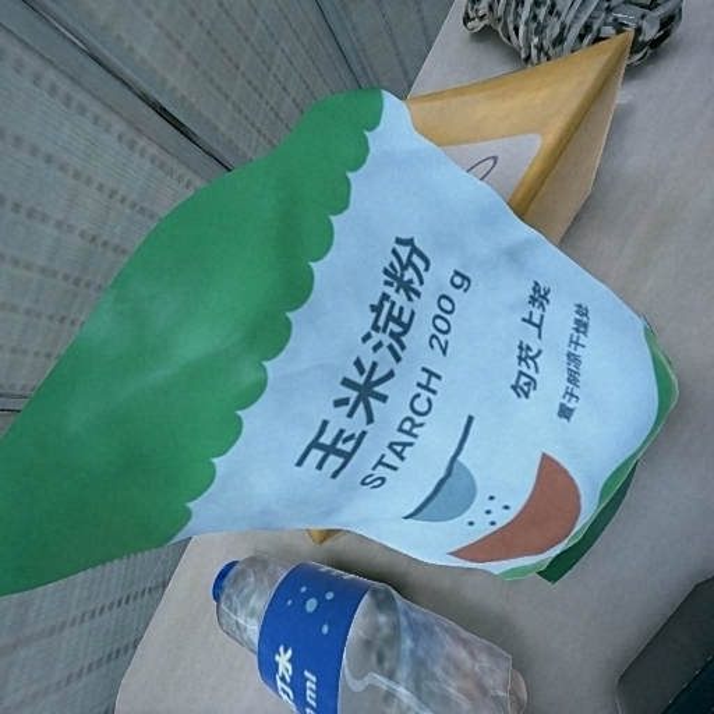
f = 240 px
- pixel <279, 485> distance to camera: 76 mm.
- pixel <660, 96> depth value: 142 mm.
- pixel <444, 448> depth (from camera): 78 mm.
- dist pixel <327, 361> to pixel <442, 76>: 364 mm.
- camera proximity pixel <615, 632> vs pixel <327, 361>: Pixel <327, 361>.
- lens-to-pixel <442, 76> distance: 251 mm.
